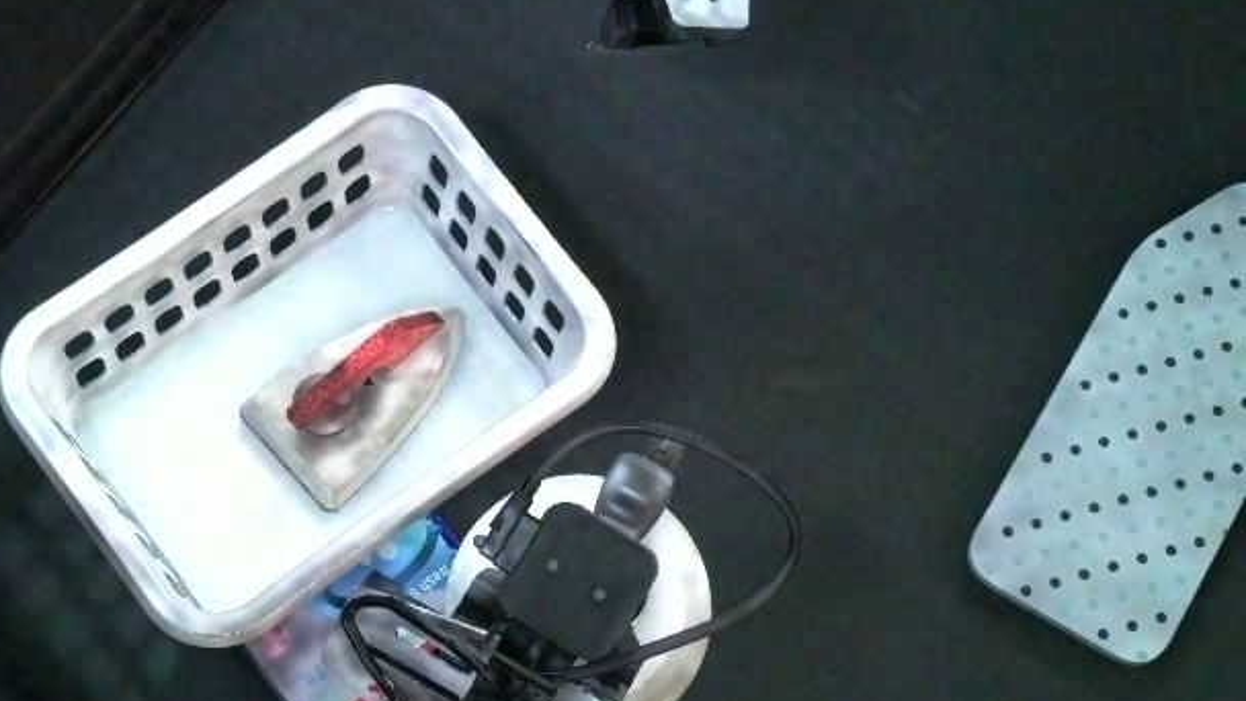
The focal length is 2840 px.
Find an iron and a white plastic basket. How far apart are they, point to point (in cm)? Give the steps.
Iron: pixel (394, 355), depth ≈ 148.5 cm
White plastic basket: pixel (240, 517), depth ≈ 150.4 cm
Offset across the image ≈ 11.9 cm
Depth offset = 150.4 - 148.5 = 1.9 cm
Straight-line distance = √(offset across the image² + depth offset²) = √(11.9² + 1.9²) = 12.1 cm
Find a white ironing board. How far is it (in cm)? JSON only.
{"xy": [1113, 560], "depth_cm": 147.9}
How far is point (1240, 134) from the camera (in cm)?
159.0
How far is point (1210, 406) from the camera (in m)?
1.507
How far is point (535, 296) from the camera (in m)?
1.473
